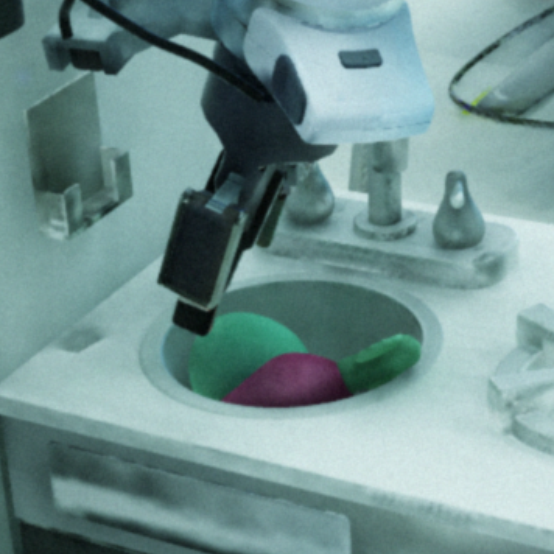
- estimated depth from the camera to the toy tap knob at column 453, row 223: 114 centimeters
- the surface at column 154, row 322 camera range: 112 centimeters
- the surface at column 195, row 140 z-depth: 122 centimeters
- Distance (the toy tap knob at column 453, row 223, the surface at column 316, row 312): 9 centimeters
